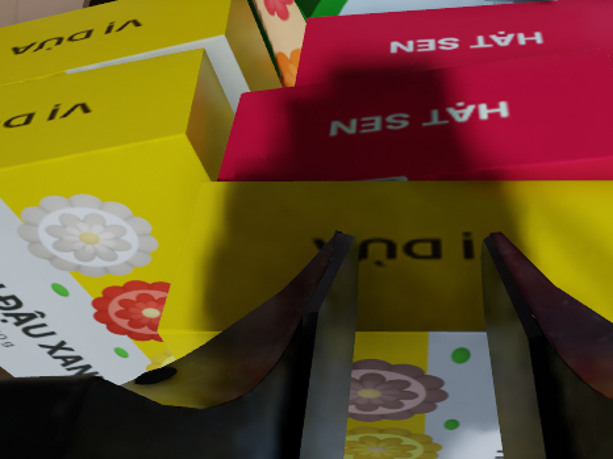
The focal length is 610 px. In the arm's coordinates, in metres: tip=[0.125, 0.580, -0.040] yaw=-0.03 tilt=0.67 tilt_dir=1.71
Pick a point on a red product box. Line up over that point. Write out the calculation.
Red product box: at (538, 124)
Where the gripper would land: (435, 181)
Gap right in the image ≈ 0.032 m
Gap up in the image ≈ 0.016 m
Image right, in the arm's axes = (cos(yaw), sin(yaw)) = (cos(-0.03), sin(-0.03)) = (1.000, -0.030)
Image up, in the arm's axes = (-sin(yaw), cos(yaw)) = (0.030, 1.000)
Move = gap right * image right + gap up * image up = 0.032 * (1.000, -0.030) + 0.016 * (0.030, 1.000) = (0.032, 0.015) m
Target = tip + move = (0.125, 0.580) + (0.032, 0.015) = (0.157, 0.595) m
Distance to move = sqrt(0.032^2 + 0.015^2) = 0.035 m
Lined up to begin with (within 0.02 m)? 0.035 >= 0.02, so no
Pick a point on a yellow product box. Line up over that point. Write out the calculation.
Yellow product box: at (161, 19)
Where the gripper would land: (435, 181)
Gap right in the image ≈ -0.118 m
Gap up in the image ≈ 0.051 m
Image right, in the arm's axes = (cos(yaw), sin(yaw)) = (cos(-0.03), sin(-0.03)) = (1.000, -0.030)
Image up, in the arm's axes = (-sin(yaw), cos(yaw)) = (0.030, 1.000)
Move = gap right * image right + gap up * image up = -0.118 * (1.000, -0.030) + 0.051 * (0.030, 1.000) = (-0.116, 0.055) m
Target = tip + move = (0.125, 0.580) + (-0.116, 0.055) = (0.009, 0.635) m
Distance to move = sqrt((-0.116)^2 + 0.055^2) = 0.128 m
Lined up to begin with (within 0.02 m)? 0.128 >= 0.02, so no
